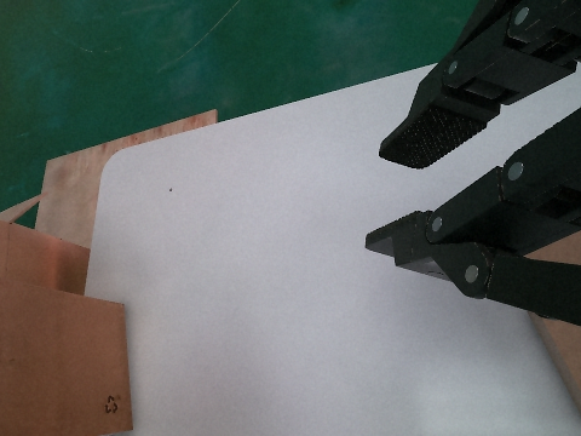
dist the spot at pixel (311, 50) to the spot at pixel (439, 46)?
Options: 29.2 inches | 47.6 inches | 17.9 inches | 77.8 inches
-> 17.9 inches
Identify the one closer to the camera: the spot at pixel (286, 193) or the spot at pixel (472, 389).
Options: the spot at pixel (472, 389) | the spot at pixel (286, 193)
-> the spot at pixel (472, 389)
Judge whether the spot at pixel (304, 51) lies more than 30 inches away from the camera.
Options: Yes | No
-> Yes
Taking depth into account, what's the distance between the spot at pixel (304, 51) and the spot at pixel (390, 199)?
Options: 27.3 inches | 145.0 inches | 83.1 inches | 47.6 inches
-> 47.6 inches
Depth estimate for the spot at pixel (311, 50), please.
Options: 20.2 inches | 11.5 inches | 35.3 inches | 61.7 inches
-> 61.7 inches
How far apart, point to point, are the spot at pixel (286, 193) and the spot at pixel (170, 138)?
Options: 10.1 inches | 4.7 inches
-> 10.1 inches
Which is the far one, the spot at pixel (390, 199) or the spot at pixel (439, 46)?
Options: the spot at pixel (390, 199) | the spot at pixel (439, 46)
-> the spot at pixel (439, 46)
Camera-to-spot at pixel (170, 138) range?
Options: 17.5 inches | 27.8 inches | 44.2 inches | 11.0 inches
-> 27.8 inches
